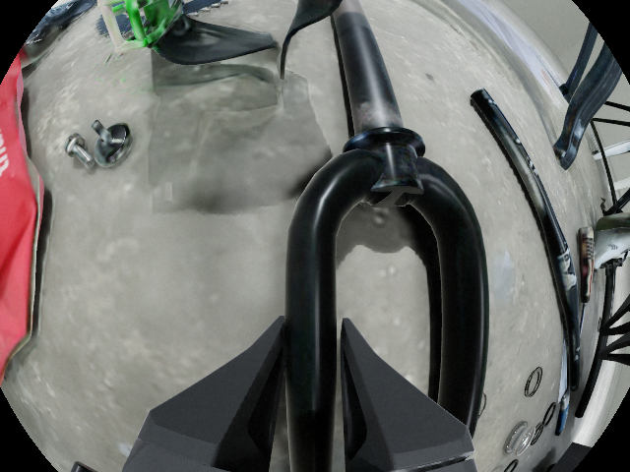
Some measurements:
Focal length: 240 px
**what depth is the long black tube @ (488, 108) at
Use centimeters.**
Approximately 18.2 centimeters.

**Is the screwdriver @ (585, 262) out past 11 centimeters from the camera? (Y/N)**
Y.

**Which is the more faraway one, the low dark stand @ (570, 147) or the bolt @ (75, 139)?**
The low dark stand.

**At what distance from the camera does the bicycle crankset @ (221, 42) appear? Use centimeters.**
Approximately 11.0 centimeters.

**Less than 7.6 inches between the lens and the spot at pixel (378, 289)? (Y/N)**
Y.

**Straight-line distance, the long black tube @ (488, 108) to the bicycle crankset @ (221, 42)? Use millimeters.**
Approximately 253 millimeters.

